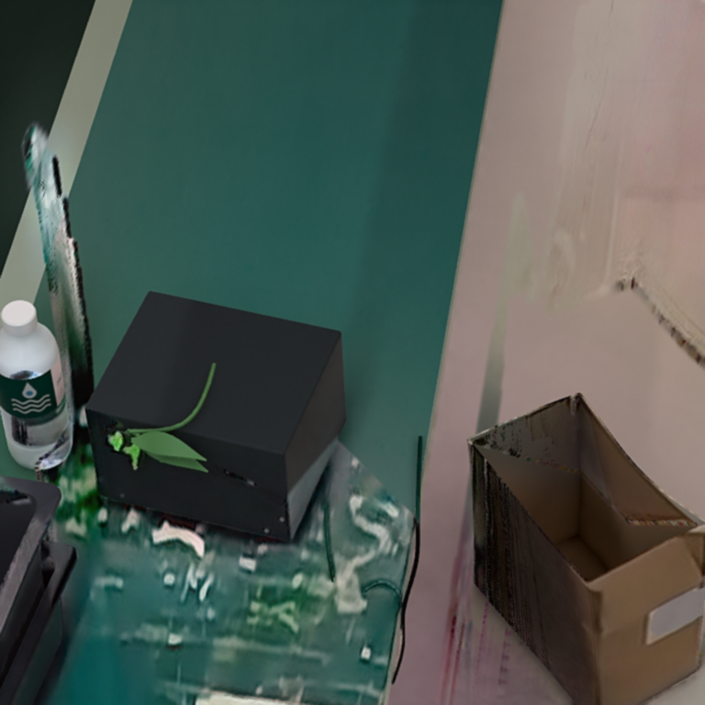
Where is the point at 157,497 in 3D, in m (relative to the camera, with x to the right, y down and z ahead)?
(-0.173, 0.129, 2.210)

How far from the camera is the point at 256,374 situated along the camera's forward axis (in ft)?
7.122

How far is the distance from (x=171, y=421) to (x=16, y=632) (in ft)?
0.766

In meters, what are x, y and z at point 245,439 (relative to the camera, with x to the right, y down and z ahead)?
(-0.091, 0.074, 2.121)

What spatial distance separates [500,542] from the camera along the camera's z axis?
9.623ft

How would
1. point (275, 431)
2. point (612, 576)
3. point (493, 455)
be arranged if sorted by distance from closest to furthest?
point (275, 431), point (612, 576), point (493, 455)

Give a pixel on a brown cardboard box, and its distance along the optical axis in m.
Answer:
(563, 516), 3.073 m

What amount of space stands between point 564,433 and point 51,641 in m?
1.012

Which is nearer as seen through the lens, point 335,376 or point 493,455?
point 335,376

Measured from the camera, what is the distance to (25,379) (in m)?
2.169

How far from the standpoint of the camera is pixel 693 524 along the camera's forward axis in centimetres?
278.1

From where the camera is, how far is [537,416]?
291.8 centimetres

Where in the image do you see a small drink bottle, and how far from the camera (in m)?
(33, 374), 2.167 m

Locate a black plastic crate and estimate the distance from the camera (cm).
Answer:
(18, 679), 198.8 cm

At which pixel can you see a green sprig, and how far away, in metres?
[177, 455], 2.106 metres

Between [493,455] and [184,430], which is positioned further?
[493,455]

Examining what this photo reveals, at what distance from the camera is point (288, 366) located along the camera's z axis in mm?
2176

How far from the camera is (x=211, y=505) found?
219.2cm

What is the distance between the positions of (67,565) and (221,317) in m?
0.286

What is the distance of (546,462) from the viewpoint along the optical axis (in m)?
2.984

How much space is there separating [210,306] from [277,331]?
2.74 inches
